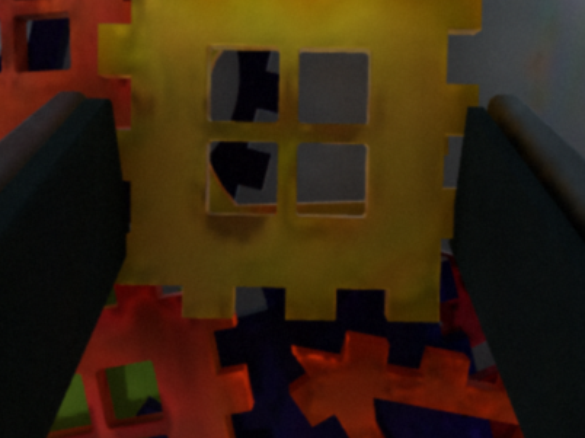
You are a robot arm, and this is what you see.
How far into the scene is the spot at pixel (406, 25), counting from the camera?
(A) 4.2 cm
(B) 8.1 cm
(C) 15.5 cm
(B) 8.1 cm
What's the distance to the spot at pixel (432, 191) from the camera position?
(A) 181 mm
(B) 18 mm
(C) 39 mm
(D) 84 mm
(D) 84 mm
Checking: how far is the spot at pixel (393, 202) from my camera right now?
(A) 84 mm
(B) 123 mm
(A) 84 mm
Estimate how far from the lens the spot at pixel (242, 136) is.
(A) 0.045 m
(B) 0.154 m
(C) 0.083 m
(C) 0.083 m
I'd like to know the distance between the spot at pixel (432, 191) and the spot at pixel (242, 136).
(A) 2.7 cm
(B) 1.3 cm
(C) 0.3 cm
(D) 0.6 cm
(A) 2.7 cm
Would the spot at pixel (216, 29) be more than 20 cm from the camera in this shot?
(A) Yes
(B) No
(B) No
